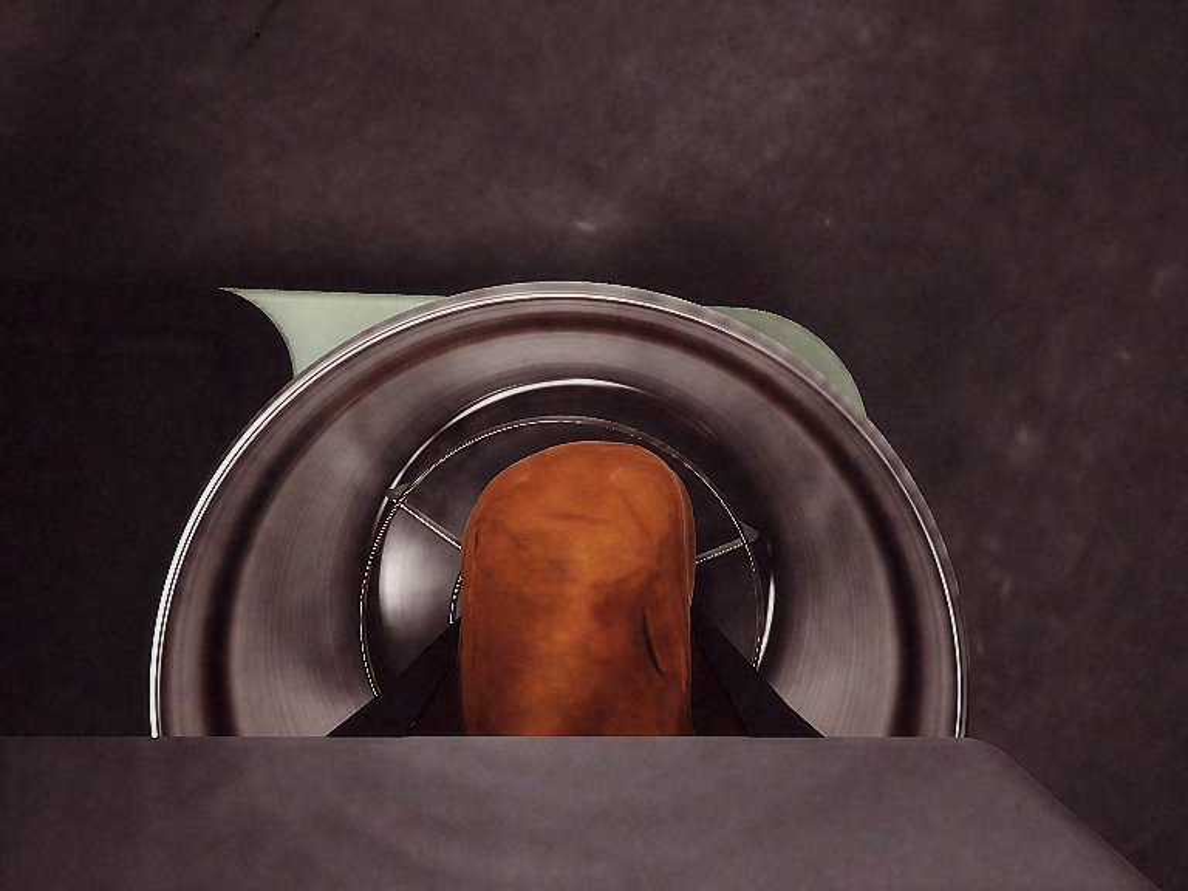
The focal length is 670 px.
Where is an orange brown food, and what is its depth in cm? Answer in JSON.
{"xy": [557, 593], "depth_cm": 11.9}
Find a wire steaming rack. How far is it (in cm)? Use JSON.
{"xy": [404, 494], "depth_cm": 18.0}
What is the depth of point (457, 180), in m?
0.267
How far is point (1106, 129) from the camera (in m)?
0.271
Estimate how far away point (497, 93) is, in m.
0.267
